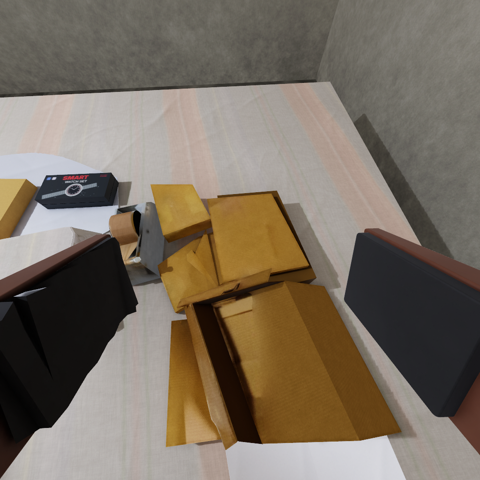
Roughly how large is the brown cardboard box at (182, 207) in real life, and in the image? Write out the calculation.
True size ≈ 11.5 cm
Edges: (158, 214), (202, 202)
Apparent size = sqrt((202 - 158)^2 + (214 - 202)^2) = 46 px
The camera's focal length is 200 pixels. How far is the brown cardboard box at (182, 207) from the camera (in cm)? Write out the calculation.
Distance from the camera = focal length * true size / apparent size = 200 * 11.5 / 46 = 50.0 cm
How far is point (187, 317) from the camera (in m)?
0.348
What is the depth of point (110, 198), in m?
0.607
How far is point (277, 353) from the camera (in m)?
0.337
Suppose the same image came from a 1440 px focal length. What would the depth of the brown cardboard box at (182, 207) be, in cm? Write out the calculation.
Distance from the camera = focal length * true size / apparent size = 1440 * 11.5 / 46 = 360.0 cm
